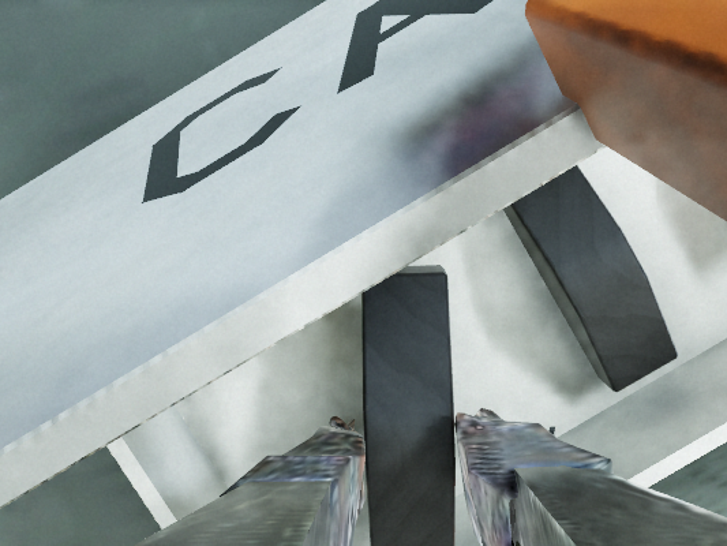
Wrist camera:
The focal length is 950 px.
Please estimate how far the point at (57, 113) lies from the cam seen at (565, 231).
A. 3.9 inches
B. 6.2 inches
A
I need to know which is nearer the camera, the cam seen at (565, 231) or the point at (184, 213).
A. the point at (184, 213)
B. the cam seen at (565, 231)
A
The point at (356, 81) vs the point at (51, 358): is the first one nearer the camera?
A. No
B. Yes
A
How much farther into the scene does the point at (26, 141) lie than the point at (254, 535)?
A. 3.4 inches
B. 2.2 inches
A
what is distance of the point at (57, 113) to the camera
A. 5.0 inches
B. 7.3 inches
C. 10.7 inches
B
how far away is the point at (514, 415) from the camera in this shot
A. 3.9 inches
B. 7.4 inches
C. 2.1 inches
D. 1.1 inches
B
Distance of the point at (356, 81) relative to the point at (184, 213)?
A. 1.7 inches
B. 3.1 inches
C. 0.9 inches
C
